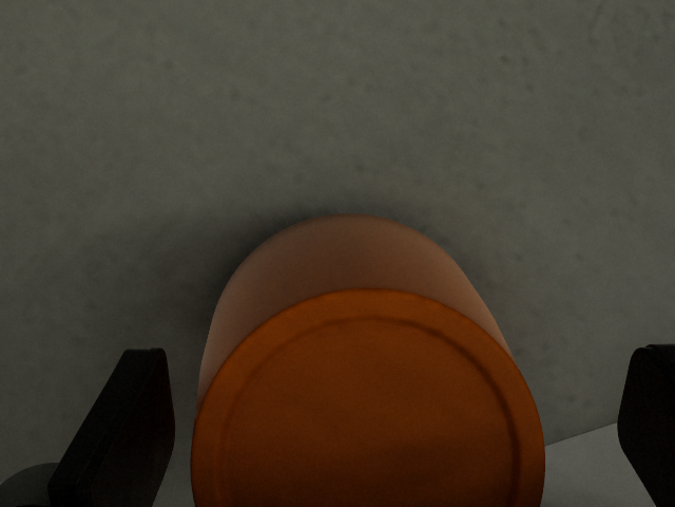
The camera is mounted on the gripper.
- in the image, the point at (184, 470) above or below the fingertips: below
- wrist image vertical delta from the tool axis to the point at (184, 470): 50 millimeters down
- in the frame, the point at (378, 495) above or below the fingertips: below
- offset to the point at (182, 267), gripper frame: 52 millimeters to the left / 1 millimeter up / 40 millimeters forward
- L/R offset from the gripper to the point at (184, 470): 52 millimeters to the left
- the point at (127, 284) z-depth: 168 millimeters
